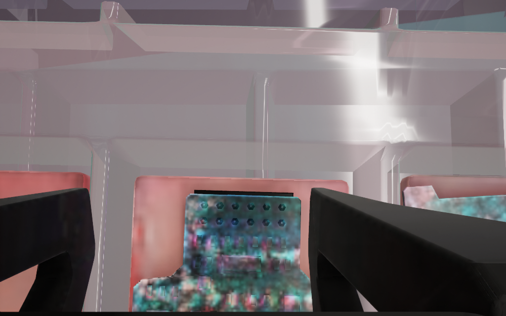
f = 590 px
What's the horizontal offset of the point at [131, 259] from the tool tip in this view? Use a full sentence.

To line the gripper up with the point at [131, 259], it needs to move 22 mm left.

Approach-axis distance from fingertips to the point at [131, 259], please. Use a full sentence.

Along the tool axis, the point at [131, 259] sits beyond the tool tip by 34 mm.

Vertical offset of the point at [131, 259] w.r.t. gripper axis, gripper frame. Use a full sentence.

On the wrist cam picture, the point at [131, 259] is away from where the fingers aim, vertically, by 30 mm down.

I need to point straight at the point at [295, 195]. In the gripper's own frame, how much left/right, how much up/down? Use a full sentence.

The alignment correction needed for the point at [295, 195] in the end effector's frame is 21 mm right and 15 mm down.

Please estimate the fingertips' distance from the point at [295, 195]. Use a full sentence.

The point at [295, 195] sits 50 mm from the gripper's fingertips.

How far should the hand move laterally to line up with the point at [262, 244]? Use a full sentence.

The lateral shift required before the jaws line up with the point at [262, 244] is 12 mm right.

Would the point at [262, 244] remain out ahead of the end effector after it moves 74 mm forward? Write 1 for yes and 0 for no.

0

